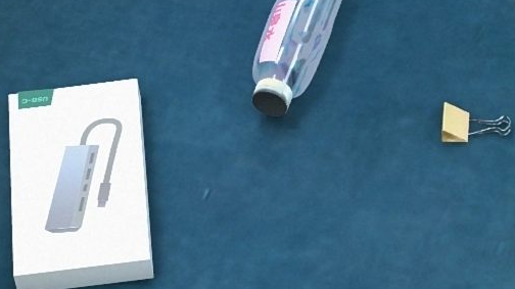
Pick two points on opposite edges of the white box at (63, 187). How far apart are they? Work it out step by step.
True size ≈ 11.0 cm
Edges: (11, 191), (147, 181)
Size in pixels = √((147 − 11)² + (191 − 181)²) = 136 px
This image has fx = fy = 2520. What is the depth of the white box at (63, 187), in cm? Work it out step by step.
Depth = focal length × true size / size in pixels = 2520 × 11.0 / 136 = 203.8 cm
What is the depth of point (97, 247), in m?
1.984
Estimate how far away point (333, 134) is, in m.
2.075
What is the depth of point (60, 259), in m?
1.978
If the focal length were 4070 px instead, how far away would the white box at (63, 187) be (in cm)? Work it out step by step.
Depth = focal length × true size / size in pixels = 4070 × 11.0 / 136 = 329.2 cm
